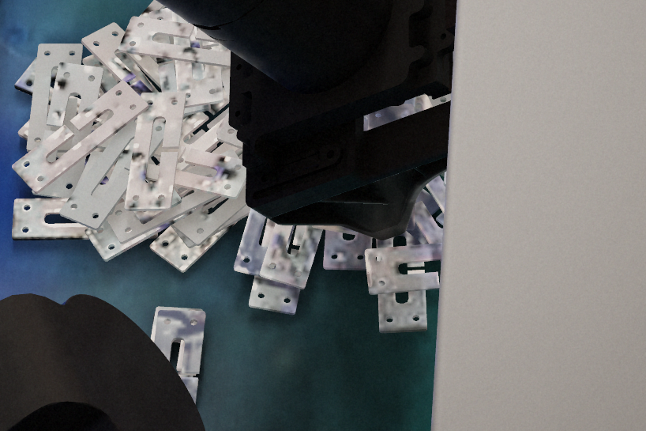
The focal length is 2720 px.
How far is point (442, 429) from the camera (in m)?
0.473
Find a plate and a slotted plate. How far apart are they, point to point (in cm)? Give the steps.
Plate: at (274, 300), depth: about 105.3 cm
Slotted plate: at (274, 255), depth: about 105.8 cm
Gap across the image: about 1.7 cm
Depth gap = 105.8 - 105.3 = 0.5 cm
Distance = sqrt(gap across the image^2 + depth gap^2) = sqrt(1.7^2 + 0.5^2) = 1.8 cm
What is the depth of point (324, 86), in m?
0.970
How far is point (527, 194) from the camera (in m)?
0.502
